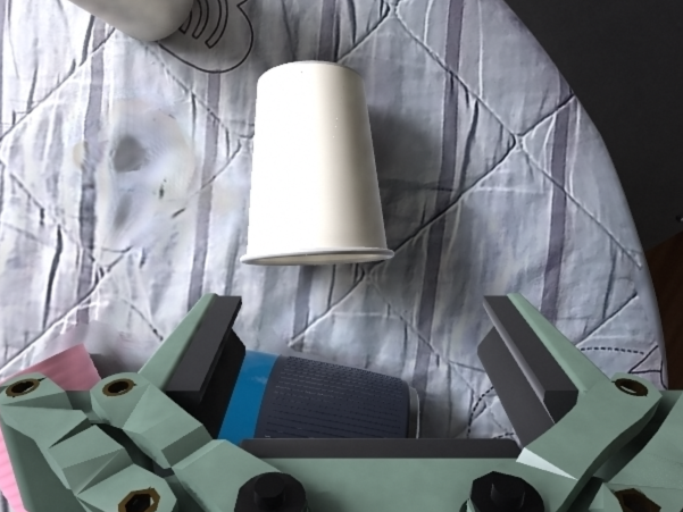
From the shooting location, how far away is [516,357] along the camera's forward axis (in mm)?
126

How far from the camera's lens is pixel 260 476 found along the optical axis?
76 mm

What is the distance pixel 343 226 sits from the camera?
7.90 inches

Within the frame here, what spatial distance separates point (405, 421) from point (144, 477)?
149mm

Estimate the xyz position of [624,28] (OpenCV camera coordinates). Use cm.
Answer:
(34.8, -28.0, 59.8)

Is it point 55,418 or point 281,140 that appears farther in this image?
point 281,140

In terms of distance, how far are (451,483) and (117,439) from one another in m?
0.065

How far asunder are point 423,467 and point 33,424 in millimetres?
71

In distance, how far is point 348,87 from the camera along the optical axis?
8.45 inches

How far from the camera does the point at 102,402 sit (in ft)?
0.311

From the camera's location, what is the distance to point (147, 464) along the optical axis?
0.100 metres

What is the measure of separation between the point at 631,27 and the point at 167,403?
0.707 metres

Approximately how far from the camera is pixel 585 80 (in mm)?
604

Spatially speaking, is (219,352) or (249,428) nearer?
(219,352)

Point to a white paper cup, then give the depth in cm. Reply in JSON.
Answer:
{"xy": [303, 167], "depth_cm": 20.2}

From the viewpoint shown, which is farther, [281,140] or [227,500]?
[281,140]

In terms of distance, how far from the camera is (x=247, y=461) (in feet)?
0.264

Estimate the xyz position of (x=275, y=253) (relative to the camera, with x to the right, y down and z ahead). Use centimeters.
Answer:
(-2.7, -0.1, 19.7)
